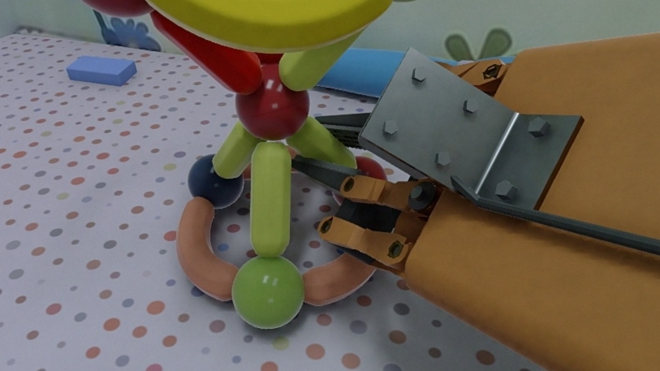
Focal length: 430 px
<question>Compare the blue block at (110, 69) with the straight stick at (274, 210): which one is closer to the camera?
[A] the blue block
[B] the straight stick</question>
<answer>B</answer>
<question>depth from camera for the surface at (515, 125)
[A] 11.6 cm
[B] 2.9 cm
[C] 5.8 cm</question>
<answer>A</answer>
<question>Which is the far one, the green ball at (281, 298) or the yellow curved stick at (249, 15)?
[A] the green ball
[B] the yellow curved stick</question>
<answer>A</answer>
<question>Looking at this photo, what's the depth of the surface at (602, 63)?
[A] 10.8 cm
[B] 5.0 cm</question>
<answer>A</answer>
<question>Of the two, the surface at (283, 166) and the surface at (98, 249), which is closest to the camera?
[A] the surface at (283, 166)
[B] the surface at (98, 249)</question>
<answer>A</answer>
